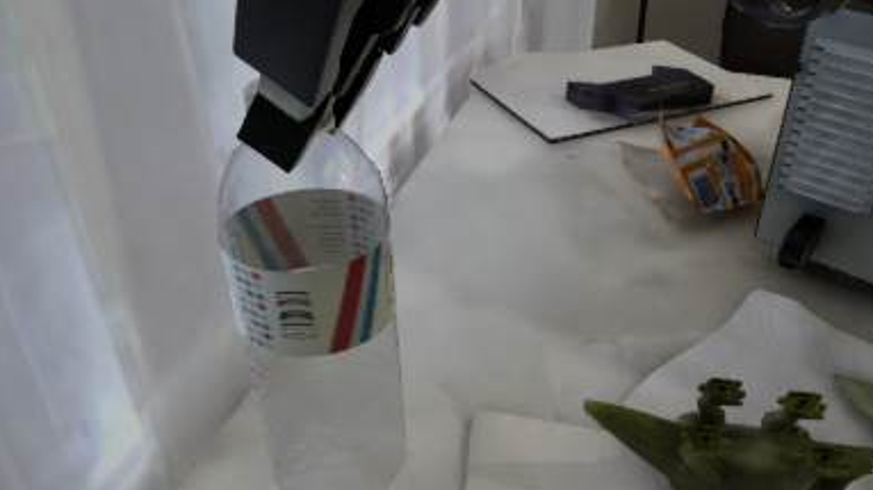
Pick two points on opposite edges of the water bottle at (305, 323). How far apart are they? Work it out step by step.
Physical span ≈ 6.1 cm
Endpoints: (241, 337), (396, 304)
Apparent span = √((396 - 241)² + (337 - 304)²) = 158 px
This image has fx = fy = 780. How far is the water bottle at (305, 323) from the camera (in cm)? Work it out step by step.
Depth = focal length × physical span / apparent span = 780 × 6.1 / 158 = 30.1 cm
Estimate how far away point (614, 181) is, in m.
0.710
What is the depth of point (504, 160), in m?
0.734
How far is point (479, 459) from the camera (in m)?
0.432
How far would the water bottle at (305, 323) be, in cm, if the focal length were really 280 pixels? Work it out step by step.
Depth = focal length × physical span / apparent span = 280 × 6.1 / 158 = 10.8 cm
